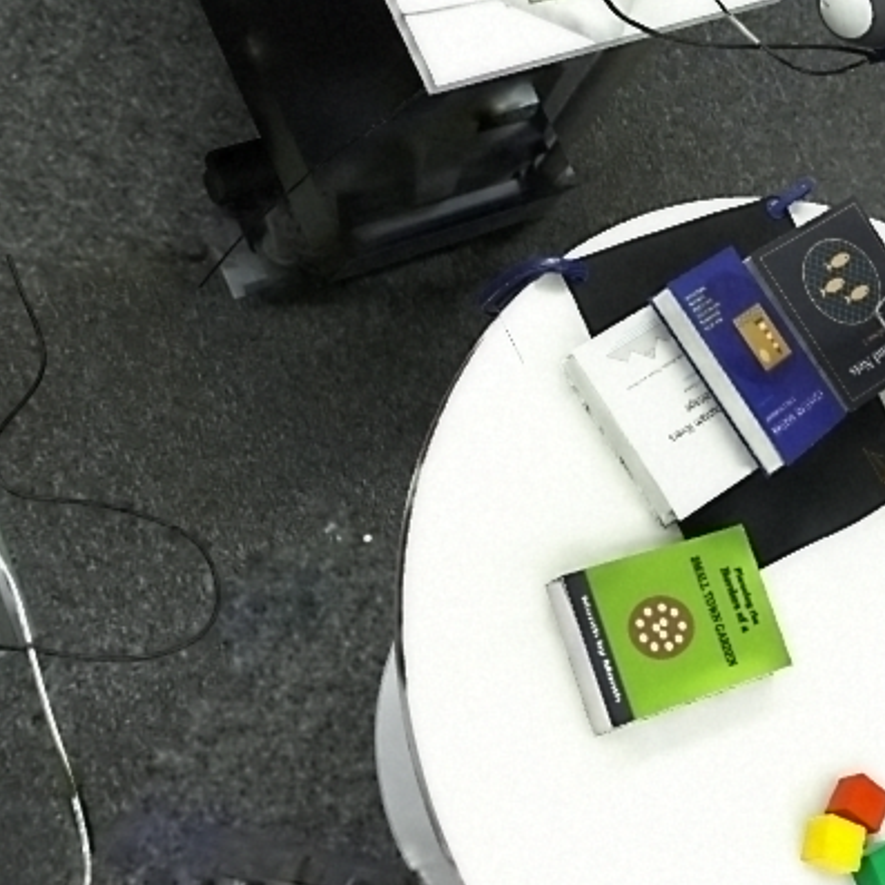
real width of the green book at column 616, row 625 (meters): 0.18
the blue book at column 772, row 368 span (meters): 0.26
distance from camera to the green book at column 616, row 625 (meters): 2.10
